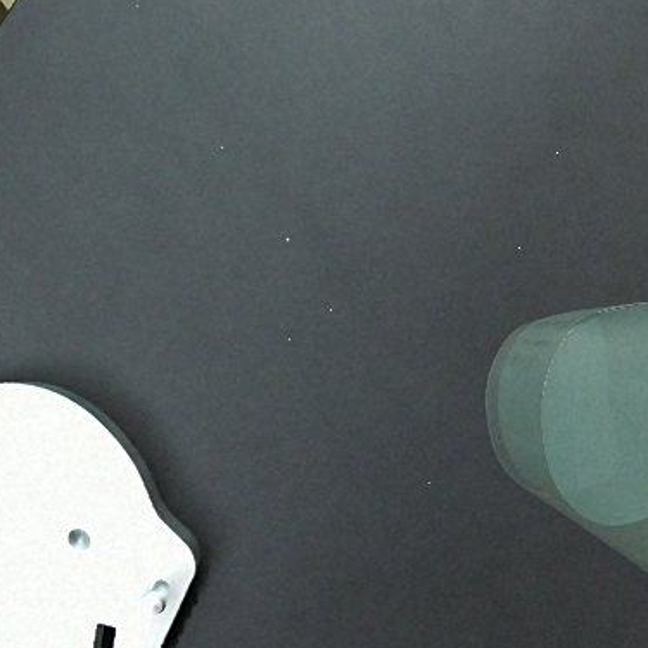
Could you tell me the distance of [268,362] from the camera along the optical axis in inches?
12.82

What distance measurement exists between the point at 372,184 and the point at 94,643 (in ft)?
0.917

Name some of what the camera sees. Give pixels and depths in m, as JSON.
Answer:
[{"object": "mounting plate", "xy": [54, 541], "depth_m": 0.293}]

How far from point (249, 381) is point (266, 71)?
0.540 feet

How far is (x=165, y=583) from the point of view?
0.962ft

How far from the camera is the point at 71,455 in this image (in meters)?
0.295

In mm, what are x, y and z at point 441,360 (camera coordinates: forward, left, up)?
(332, -61, -19)

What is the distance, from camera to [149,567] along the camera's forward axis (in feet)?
0.971

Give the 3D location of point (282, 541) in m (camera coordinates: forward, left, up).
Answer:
(0.323, 0.020, -0.112)

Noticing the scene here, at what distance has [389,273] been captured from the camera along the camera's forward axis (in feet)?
1.089

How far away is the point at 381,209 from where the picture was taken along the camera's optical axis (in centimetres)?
33.3

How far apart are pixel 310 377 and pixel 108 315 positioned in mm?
108

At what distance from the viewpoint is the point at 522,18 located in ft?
1.128

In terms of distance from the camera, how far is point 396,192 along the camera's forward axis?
33.4 cm

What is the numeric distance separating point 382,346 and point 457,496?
0.292 feet

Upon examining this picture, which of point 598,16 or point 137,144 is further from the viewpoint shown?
point 598,16
